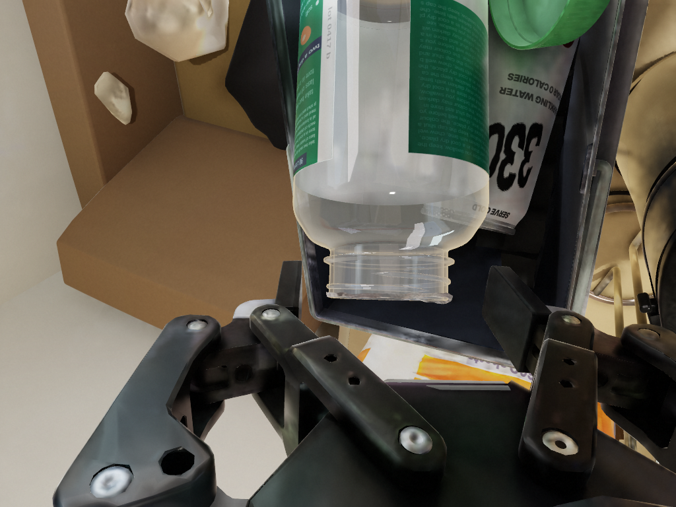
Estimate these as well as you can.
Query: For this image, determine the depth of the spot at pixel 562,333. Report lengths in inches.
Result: 4.7 inches
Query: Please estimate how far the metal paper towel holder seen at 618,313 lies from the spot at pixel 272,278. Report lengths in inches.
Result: 21.4 inches
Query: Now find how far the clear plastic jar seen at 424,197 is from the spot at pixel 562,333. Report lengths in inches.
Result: 2.4 inches
